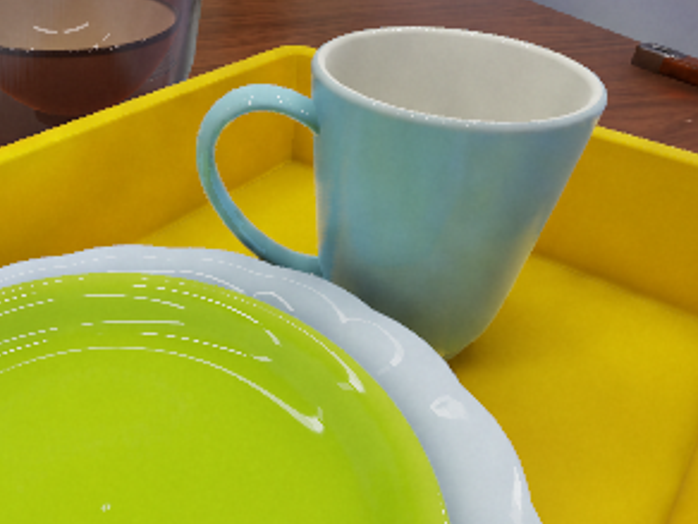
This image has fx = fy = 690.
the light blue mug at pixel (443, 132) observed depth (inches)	7.3
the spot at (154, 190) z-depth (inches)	11.4
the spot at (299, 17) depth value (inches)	24.4
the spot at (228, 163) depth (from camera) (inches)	12.9
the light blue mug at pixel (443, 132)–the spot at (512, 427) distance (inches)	4.1
